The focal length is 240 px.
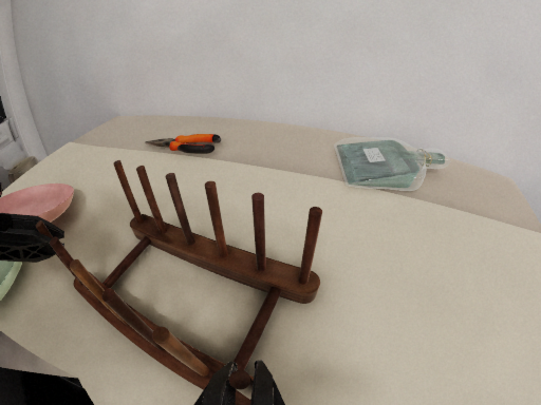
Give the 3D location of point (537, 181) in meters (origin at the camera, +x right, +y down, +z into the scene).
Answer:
(0.713, -0.055, 0.347)

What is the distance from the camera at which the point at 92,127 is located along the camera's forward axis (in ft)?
2.534

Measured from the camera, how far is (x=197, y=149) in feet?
1.293

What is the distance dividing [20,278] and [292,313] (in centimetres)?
34.6

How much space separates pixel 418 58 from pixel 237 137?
1.321ft

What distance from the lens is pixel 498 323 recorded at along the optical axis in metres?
0.145

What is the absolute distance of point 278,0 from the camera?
1.172 feet

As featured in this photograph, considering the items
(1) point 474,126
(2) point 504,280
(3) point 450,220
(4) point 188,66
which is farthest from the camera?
(4) point 188,66

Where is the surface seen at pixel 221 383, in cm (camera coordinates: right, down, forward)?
(-1.8, 6.6, 6.9)

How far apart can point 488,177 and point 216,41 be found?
26.91 inches

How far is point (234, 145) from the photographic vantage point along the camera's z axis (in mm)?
431

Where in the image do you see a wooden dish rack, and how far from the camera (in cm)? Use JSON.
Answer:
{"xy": [180, 355], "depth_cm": 9.1}

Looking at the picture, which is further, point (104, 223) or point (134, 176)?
point (134, 176)

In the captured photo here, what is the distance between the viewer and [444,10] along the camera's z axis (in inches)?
10.15

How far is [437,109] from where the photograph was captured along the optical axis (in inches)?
15.24

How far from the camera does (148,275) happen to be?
0.688ft

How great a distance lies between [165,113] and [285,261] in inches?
23.30

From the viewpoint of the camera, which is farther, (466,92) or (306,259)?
(466,92)
